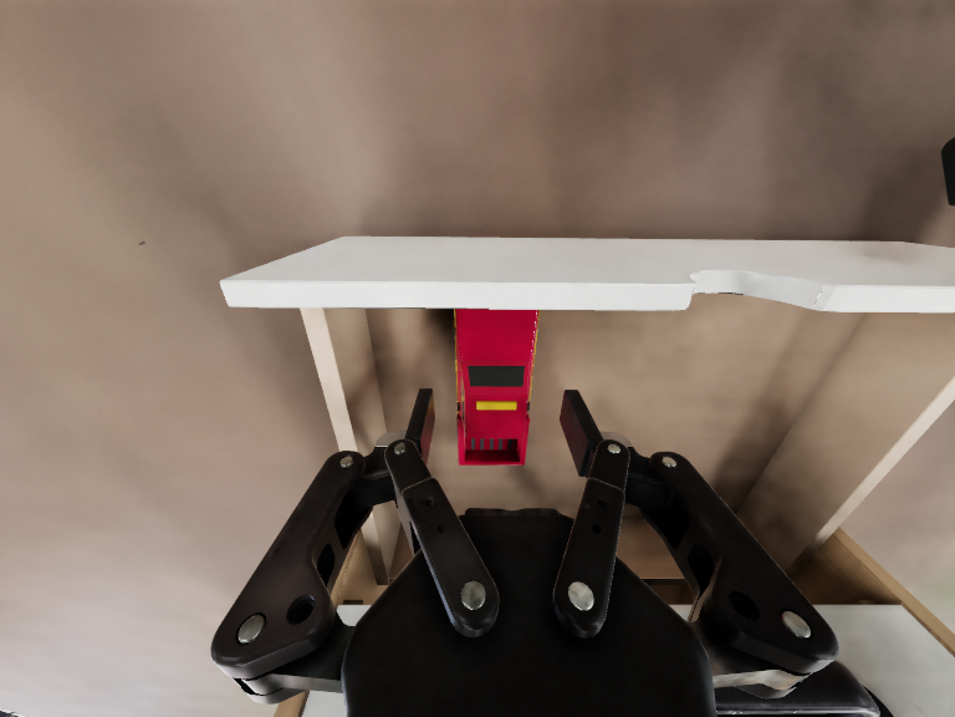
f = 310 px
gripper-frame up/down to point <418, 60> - up 15.3 cm
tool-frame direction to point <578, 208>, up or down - up
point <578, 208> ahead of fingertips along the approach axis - 6.4 cm
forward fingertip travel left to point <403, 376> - 3.6 cm
